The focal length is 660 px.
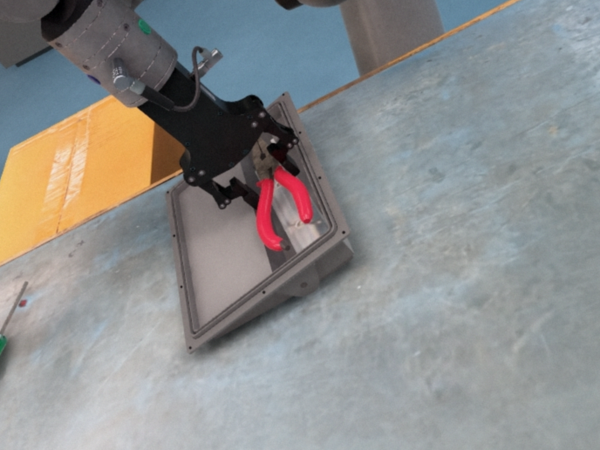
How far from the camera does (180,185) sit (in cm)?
68.8

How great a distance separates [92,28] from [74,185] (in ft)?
1.942

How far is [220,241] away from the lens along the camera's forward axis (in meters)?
0.604

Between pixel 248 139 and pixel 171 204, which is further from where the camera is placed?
pixel 171 204

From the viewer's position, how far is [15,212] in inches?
40.47

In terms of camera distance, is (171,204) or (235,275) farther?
(171,204)

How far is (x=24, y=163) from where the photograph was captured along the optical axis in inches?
44.08

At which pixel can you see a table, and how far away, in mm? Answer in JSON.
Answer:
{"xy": [463, 25], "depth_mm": 670}

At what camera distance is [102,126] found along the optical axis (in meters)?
1.068

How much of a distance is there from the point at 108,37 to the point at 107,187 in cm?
52.2

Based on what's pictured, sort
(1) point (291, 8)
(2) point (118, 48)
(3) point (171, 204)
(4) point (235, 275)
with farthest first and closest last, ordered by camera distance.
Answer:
(1) point (291, 8)
(3) point (171, 204)
(4) point (235, 275)
(2) point (118, 48)

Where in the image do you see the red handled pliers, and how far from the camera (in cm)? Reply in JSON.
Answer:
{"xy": [270, 240], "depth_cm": 53.4}

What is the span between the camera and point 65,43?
17.41 inches

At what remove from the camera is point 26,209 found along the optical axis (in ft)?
3.332

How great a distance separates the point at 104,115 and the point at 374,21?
48.2cm

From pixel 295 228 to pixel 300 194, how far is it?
0.139ft

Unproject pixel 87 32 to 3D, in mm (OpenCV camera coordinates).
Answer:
(-141, -128, 438)

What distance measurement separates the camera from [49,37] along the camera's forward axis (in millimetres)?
440

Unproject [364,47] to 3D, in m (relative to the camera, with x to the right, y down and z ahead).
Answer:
(0.113, -0.313, 1.158)
